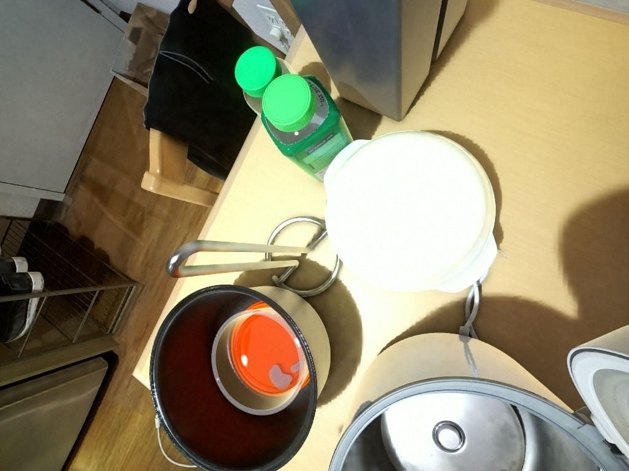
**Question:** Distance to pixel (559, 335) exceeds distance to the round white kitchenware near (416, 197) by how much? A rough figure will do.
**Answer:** 8 centimetres

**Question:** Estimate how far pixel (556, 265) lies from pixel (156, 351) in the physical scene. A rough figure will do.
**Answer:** 56 centimetres

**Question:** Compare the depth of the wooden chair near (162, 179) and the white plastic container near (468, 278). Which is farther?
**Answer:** The wooden chair

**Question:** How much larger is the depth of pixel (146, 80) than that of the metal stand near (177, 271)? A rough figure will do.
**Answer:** 122 centimetres

